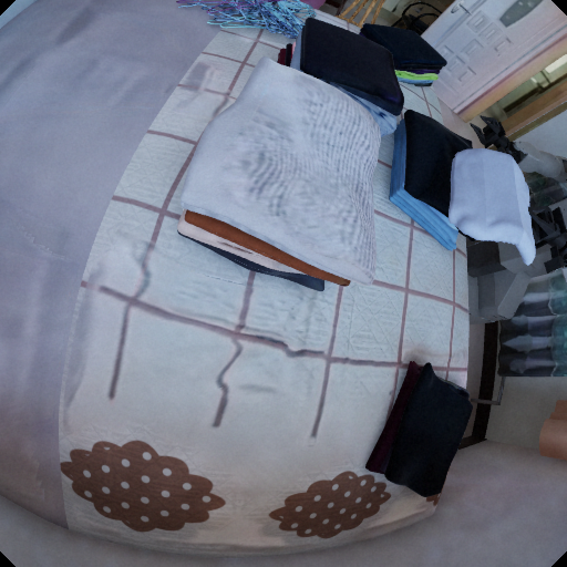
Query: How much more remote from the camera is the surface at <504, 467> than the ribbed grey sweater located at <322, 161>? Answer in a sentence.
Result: The surface at <504, 467> is more remote from the camera than the ribbed grey sweater located at <322, 161> by 14.2 inches.
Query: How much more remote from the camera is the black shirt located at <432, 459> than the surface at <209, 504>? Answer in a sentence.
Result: The black shirt located at <432, 459> is more remote from the camera than the surface at <209, 504> by 4.5 inches.
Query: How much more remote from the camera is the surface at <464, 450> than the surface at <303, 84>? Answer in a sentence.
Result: The surface at <464, 450> is more remote from the camera than the surface at <303, 84> by 28.1 inches.
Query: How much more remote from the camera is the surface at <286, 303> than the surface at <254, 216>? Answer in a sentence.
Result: The surface at <286, 303> is more remote from the camera than the surface at <254, 216> by 6.2 inches.
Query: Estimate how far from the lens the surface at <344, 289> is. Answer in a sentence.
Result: Relative to the camera, the surface at <344, 289> sits at a depth of 19.6 inches.
